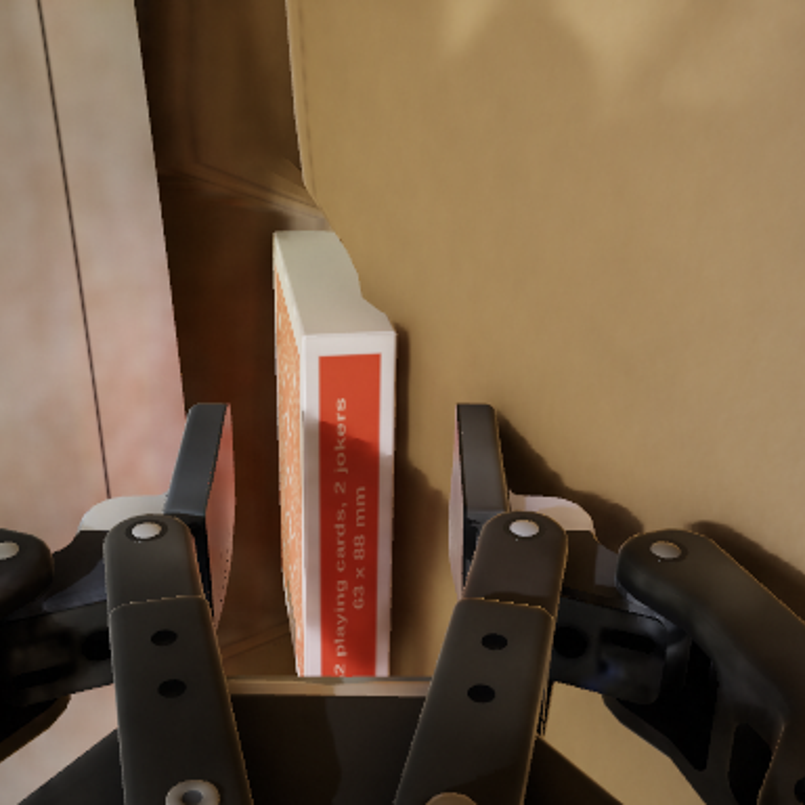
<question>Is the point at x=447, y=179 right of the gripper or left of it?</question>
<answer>Right.</answer>
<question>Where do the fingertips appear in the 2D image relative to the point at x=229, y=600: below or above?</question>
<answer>Above.</answer>
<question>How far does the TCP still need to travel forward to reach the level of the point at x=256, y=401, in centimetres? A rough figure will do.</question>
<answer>Approx. 7 centimetres.</answer>
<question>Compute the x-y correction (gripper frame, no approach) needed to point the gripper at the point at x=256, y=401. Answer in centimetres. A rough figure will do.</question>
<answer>Left by 2 centimetres / down by 3 centimetres.</answer>
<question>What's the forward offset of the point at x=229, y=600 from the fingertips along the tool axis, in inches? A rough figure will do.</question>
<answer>Approx. 3 inches.</answer>
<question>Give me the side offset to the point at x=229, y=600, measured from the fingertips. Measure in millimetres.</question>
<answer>Left by 32 millimetres.</answer>
